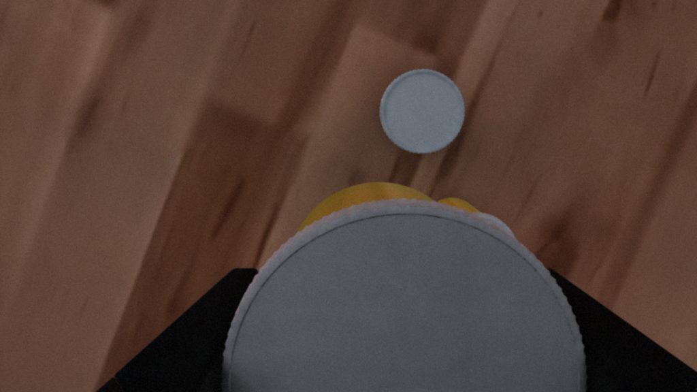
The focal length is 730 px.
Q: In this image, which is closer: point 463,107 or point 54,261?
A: Point 463,107
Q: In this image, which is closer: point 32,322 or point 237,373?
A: Point 237,373
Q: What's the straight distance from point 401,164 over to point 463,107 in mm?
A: 68 mm
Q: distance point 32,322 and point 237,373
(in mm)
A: 238 mm
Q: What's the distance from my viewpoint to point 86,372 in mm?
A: 299 mm
